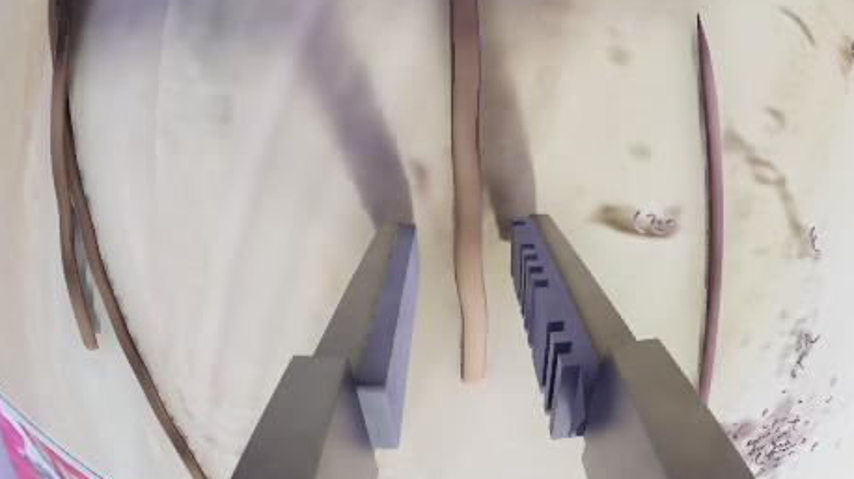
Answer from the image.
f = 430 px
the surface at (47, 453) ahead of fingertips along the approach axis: 0.9 inches
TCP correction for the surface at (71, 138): 4.1 inches to the left / 1.1 inches up
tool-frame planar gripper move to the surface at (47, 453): 11.4 inches to the left / 6.6 inches down
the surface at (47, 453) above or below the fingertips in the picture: below
